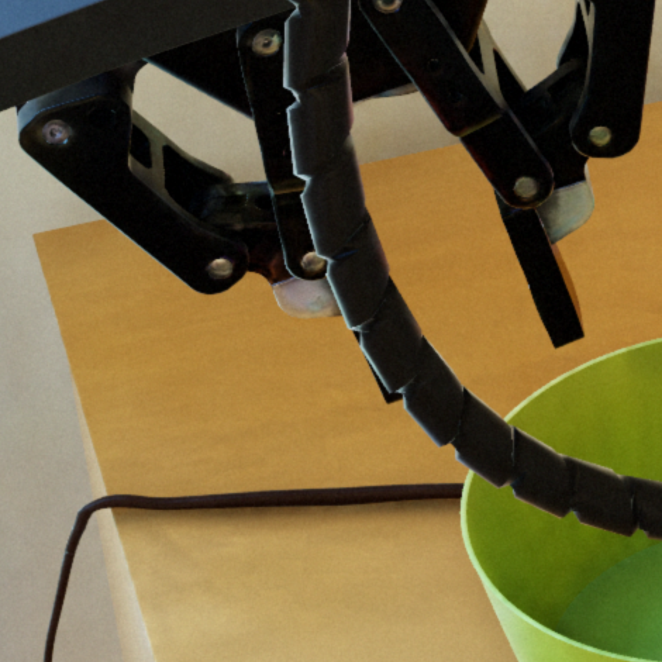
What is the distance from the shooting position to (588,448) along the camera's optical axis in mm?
1190

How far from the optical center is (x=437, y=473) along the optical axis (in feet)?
4.058

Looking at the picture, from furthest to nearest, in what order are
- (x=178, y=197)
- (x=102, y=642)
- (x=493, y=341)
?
(x=102, y=642) > (x=493, y=341) > (x=178, y=197)

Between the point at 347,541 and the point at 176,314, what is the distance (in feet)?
0.346

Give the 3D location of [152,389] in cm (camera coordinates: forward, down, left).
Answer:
(127.7, 1.4, 4.3)

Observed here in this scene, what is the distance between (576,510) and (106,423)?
362 millimetres

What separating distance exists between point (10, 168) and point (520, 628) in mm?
281

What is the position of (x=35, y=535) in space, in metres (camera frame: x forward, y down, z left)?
(1.419, 0.056, 0.080)

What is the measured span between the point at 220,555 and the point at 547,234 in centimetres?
17.4

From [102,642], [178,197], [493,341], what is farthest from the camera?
[102,642]

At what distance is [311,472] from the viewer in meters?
1.243

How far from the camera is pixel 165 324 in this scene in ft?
4.259

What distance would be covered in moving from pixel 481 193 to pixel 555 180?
0.842 ft

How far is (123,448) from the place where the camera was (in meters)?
1.259

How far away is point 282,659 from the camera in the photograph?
1.188 meters

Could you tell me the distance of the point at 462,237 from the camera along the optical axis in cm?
131.3

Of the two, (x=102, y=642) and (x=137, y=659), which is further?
(x=102, y=642)

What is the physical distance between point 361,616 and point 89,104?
0.647ft

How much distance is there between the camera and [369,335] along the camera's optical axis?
0.890m

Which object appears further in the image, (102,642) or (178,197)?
(102,642)

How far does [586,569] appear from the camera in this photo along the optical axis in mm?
1193

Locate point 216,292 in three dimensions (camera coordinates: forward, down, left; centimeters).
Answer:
(107.4, -0.8, 2.4)
